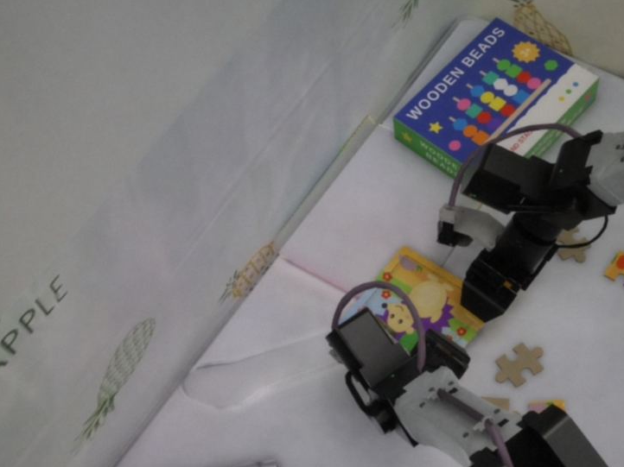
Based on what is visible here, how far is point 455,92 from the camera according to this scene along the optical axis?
132.1 centimetres

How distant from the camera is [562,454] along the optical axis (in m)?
0.698

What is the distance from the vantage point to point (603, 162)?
37.34 inches

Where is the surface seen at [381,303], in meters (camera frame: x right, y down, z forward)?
(0.090, 0.090, 1.238)

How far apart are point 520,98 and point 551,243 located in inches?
11.24

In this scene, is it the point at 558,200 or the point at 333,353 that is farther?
the point at 333,353

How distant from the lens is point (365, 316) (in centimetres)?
97.6

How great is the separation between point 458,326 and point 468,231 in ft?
0.466

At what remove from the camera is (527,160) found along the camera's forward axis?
41.22 inches

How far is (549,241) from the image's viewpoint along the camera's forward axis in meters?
1.095

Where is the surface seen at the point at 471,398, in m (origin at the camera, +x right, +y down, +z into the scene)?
(0.134, 0.139, 0.807)

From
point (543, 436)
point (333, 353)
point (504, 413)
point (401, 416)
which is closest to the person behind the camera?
point (543, 436)

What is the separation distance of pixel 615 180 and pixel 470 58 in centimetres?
45.3

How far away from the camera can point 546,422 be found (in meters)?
0.709

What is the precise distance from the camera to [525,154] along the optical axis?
1.259 metres

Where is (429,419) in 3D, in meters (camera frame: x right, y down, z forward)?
(0.100, 0.159, 0.821)

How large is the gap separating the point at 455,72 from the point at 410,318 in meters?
0.362

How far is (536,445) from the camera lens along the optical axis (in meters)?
0.728

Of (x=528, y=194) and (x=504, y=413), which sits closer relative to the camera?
(x=504, y=413)

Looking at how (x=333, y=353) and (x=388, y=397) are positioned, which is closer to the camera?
(x=388, y=397)

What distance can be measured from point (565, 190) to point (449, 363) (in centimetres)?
23.5

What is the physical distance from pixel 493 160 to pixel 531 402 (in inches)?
12.22

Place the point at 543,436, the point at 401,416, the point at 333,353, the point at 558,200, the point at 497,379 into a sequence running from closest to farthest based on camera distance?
the point at 543,436
the point at 401,416
the point at 558,200
the point at 333,353
the point at 497,379
